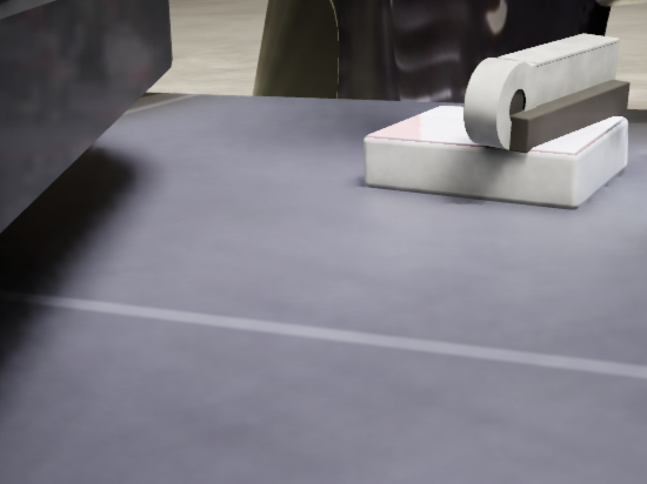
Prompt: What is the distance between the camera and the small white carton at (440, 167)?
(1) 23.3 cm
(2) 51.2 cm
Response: (2) 51.2 cm

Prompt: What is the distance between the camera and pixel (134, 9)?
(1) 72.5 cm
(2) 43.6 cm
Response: (2) 43.6 cm

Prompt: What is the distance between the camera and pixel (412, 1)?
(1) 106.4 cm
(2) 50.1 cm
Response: (1) 106.4 cm

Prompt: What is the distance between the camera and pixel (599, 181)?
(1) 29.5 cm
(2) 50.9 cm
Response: (2) 50.9 cm

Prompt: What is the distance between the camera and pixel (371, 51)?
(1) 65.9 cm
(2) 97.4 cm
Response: (2) 97.4 cm

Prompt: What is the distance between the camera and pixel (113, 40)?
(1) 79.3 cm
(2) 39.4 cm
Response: (2) 39.4 cm

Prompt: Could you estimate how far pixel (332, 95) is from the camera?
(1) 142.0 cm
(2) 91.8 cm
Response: (2) 91.8 cm

